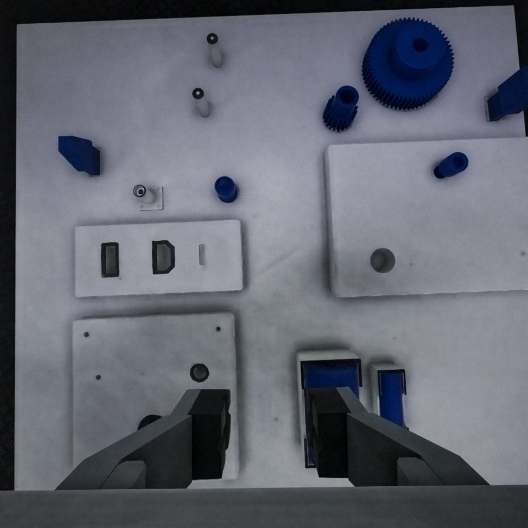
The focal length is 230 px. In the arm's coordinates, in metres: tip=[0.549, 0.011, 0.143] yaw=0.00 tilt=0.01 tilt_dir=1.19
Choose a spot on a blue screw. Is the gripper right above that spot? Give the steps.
Blue screw: pixel (447, 163)
Spot straight below the gripper: (266, 340)
Gap right in the image ≈ 0.115 m
Gap up in the image ≈ 0.115 m
Image right, in the arm's axes = (cos(yaw), sin(yaw)) = (cos(0.00), sin(0.00)) = (1.000, 0.000)
Image up, in the arm's axes = (-sin(yaw), cos(yaw)) = (0.000, 1.000)
Move = gap right · image right + gap up · image up = 0.115 · (1.000, 0.000) + 0.115 · (0.000, 1.000) = (0.115, 0.115) m
New position = tip + move = (0.549, 0.011) + (0.115, 0.115) = (0.664, 0.126) m
Length of the move = √(0.115² + 0.115²) = 0.163 m
Lined up (within 0.02 m)? 0.163 ≥ 0.02, so no
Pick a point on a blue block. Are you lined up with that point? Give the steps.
Blue block: pixel (89, 159)
Spot straight below the gripper: (266, 340)
Gap right in the image ≈ -0.121 m
Gap up in the image ≈ 0.129 m
Image right, in the arm's axes = (cos(yaw), sin(yaw)) = (cos(0.00), sin(0.00)) = (1.000, 0.000)
Image up, in the arm's axes = (-sin(yaw), cos(yaw)) = (0.000, 1.000)
Move = gap right · image right + gap up · image up = -0.121 · (1.000, 0.000) + 0.129 · (0.000, 1.000) = (-0.121, 0.129) m
New position = tip + move = (0.549, 0.011) + (-0.121, 0.129) = (0.428, 0.140) m
Length of the move = √((-0.121)² + 0.129²) = 0.177 m
Lined up (within 0.02 m)? 0.177 ≥ 0.02, so no
